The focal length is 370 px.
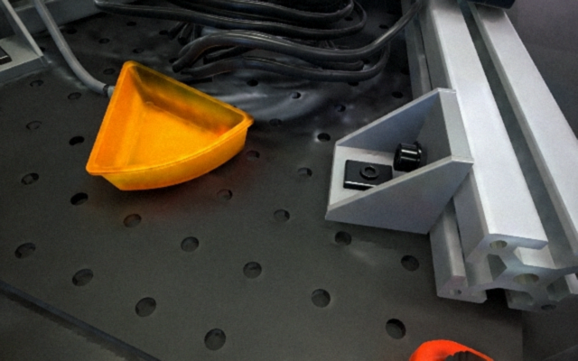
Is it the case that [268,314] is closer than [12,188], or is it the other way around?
[268,314]

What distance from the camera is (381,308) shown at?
0.123m

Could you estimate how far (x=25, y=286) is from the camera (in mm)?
122

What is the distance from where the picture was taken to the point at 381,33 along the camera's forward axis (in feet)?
0.832

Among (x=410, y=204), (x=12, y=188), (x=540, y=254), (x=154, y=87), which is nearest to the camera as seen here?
(x=540, y=254)

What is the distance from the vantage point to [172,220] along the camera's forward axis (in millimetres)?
143

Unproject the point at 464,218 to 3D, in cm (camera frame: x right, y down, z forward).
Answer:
(5.3, 1.2, 11.2)

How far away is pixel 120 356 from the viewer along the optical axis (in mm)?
120

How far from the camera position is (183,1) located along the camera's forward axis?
17.0 centimetres

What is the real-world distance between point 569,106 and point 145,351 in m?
0.263

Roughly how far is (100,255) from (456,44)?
0.557ft

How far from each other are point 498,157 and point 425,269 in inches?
1.81

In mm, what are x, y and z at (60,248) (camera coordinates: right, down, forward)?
(-82, 24, 132)

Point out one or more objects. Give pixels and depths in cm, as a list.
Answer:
- wedge tray [153,141]: 16.7 cm
- dark cable [255,60]: 15.8 cm
- grey cable [79,69]: 19.3 cm

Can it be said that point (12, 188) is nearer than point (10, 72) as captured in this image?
Yes

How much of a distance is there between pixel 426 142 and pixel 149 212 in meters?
0.109

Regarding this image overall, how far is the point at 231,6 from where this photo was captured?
6.35 inches

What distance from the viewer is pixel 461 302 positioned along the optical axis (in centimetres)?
12.6
